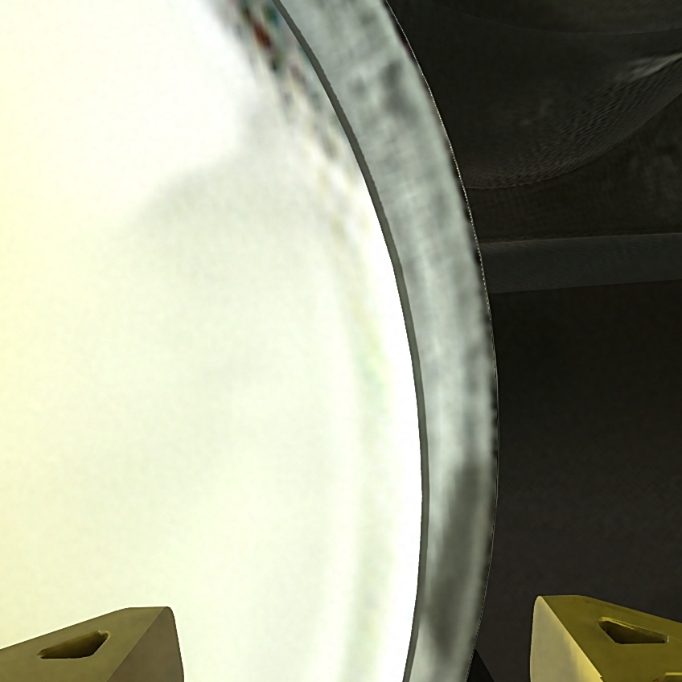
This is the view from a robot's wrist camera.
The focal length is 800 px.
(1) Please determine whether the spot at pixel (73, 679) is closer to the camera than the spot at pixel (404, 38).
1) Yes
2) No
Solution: 1
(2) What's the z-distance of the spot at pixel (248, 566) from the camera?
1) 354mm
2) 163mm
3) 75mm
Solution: 2
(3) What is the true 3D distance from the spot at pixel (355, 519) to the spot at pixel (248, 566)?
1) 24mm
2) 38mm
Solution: 1
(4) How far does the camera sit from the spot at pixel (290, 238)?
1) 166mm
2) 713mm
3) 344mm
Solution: 1
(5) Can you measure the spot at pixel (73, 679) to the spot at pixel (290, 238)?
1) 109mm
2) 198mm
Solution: 1
